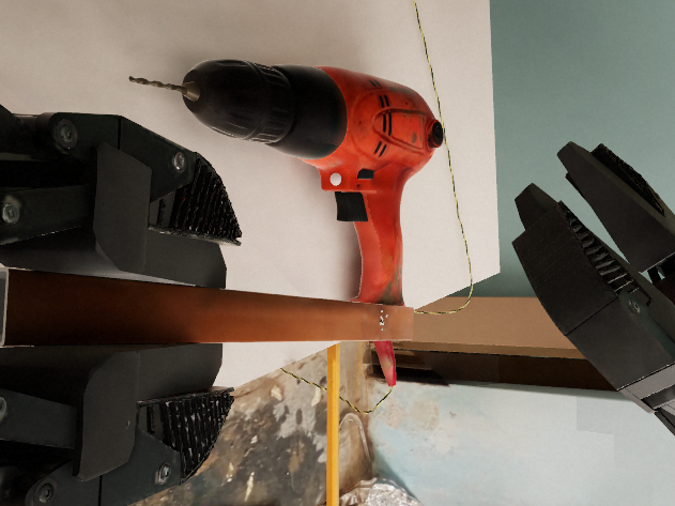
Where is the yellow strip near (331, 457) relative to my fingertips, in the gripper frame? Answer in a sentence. The gripper should go 1.2 inches left, 5.2 inches down and 12.3 inches forward.
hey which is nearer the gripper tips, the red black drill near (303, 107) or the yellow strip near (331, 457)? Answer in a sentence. The red black drill is the closer one.
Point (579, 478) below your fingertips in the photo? Yes.
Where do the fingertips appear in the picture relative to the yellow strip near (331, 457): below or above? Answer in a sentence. In the picture, the fingertips are above the yellow strip near (331, 457).
